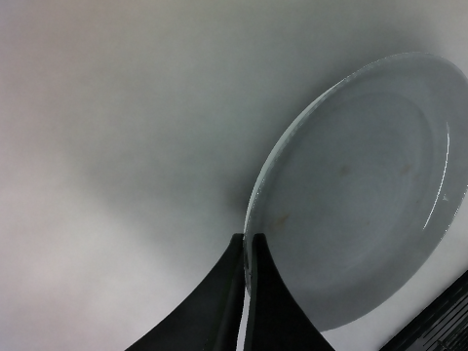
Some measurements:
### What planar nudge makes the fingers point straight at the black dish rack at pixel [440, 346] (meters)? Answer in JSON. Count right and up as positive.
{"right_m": 0.245, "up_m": -0.238}

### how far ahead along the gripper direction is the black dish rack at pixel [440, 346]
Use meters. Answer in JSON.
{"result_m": 0.084}

